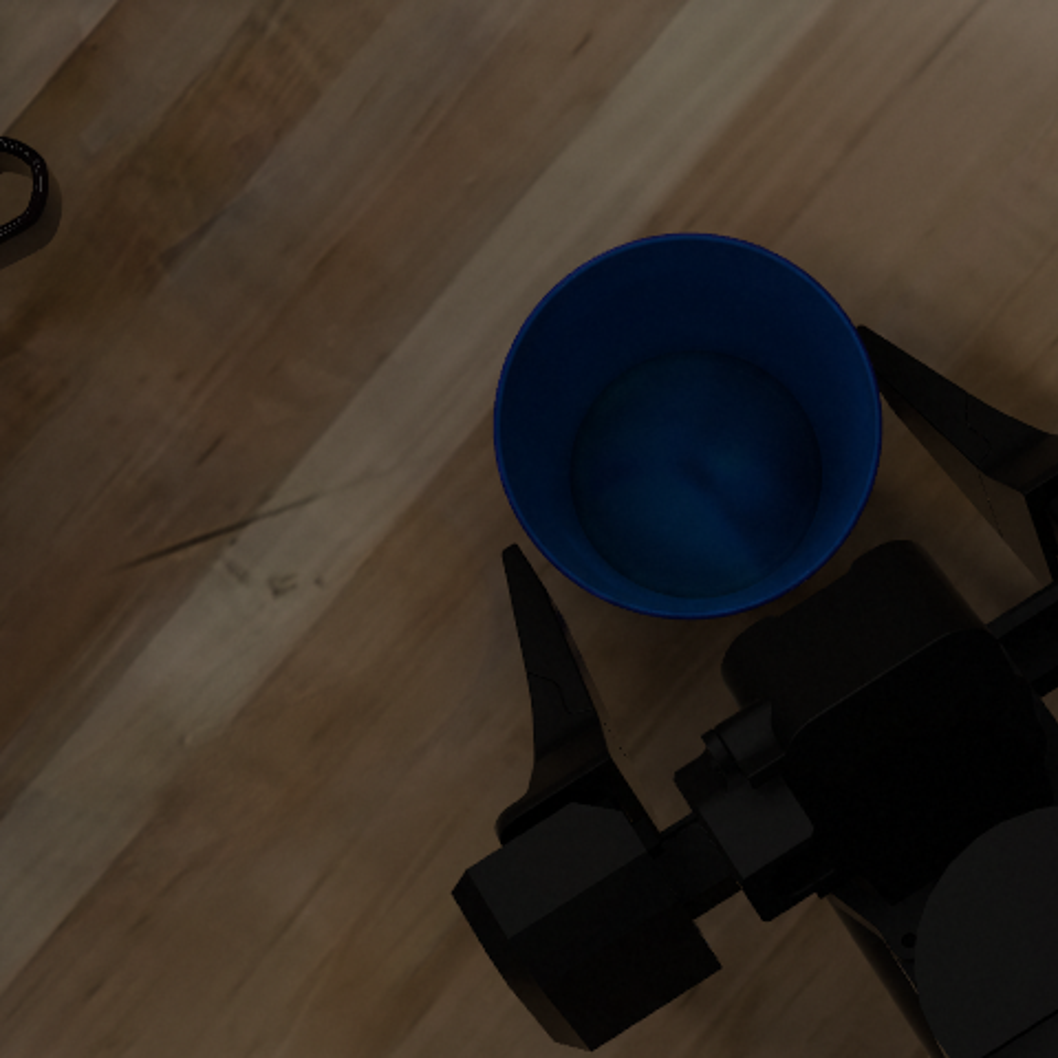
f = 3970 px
Along the viewing direction, how far away is the blue cup? Answer: 0.925m.
Is the breadth of the blue cup smaller than 0.2m? True or false? Answer: True.
